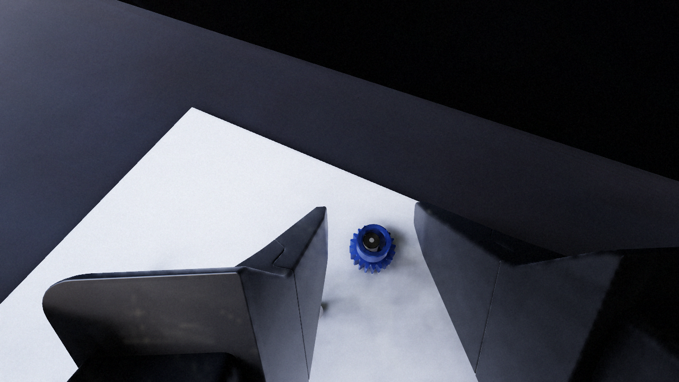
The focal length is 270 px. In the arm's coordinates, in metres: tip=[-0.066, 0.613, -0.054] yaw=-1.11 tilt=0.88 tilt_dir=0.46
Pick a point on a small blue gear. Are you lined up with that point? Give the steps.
Small blue gear: pixel (383, 258)
Where the gripper would land if lowered vertically: (368, 229)
Gap right in the image ≈ 0.007 m
Gap up in the image ≈ -0.011 m
Image right, in the arm's axes = (cos(yaw), sin(yaw)) = (cos(-1.11), sin(-1.11)) = (0.445, -0.896)
Image up, in the arm's axes = (-sin(yaw), cos(yaw)) = (0.896, 0.445)
Move = gap right × image right + gap up × image up = 0.007 × (0.445, -0.896) + (-0.011) × (0.896, 0.445) = (-0.007, -0.011) m
Target = tip + move = (-0.066, 0.613) + (-0.007, -0.011) = (-0.073, 0.602) m
Length of the move = √((-0.007)² + (-0.011)²) = 0.013 m
Lined up (within 0.02 m)? 0.013 < 0.02, so yes
